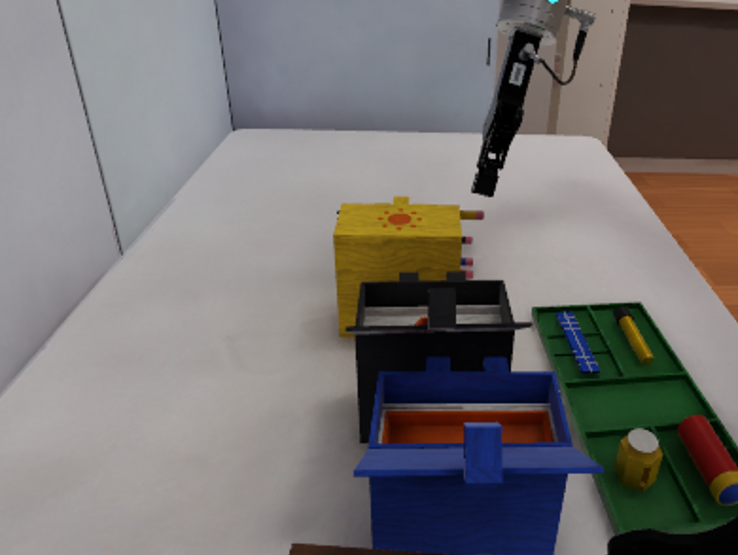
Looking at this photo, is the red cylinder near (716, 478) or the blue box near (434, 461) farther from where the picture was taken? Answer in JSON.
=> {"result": "red cylinder"}
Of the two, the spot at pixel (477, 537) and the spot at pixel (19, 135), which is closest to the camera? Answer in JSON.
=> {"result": "spot at pixel (477, 537)"}
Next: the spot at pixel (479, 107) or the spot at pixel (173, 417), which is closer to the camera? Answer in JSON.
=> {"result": "spot at pixel (173, 417)"}
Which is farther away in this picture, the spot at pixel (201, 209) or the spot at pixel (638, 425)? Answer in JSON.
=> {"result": "spot at pixel (201, 209)"}
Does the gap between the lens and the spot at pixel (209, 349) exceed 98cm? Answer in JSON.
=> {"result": false}
